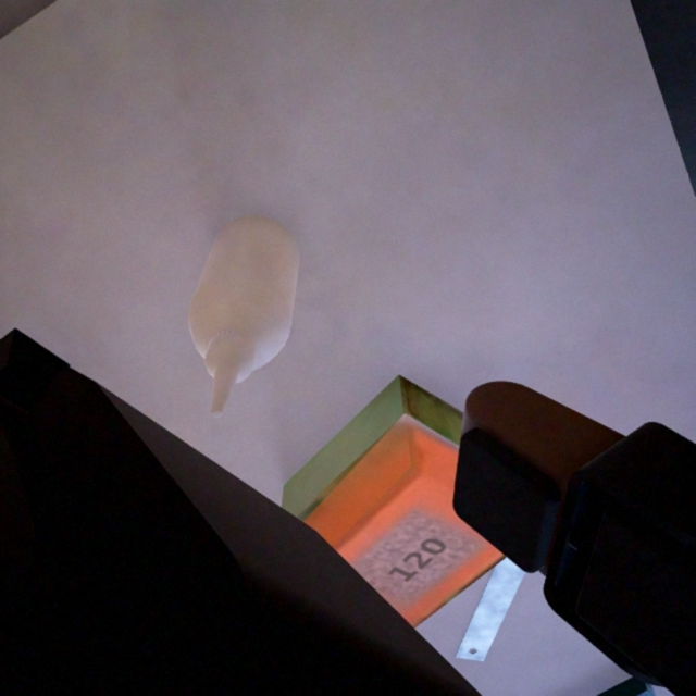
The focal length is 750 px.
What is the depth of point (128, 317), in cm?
34.0
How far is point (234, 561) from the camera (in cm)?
3.0
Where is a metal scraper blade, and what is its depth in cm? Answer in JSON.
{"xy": [492, 619], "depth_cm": 44.1}
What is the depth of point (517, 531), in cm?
13.5
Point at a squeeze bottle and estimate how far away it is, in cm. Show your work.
Pixel: (265, 283)
Edge pixels: (200, 278), (293, 302)
Size in pixels = sqrt((293 - 200)^2 + (302 - 278)^2) = 96 px
Physical size: about 3.5 cm
Depth = focal length * physical size / size in pixels = 750 * 3.5 / 96 = 27.3 cm
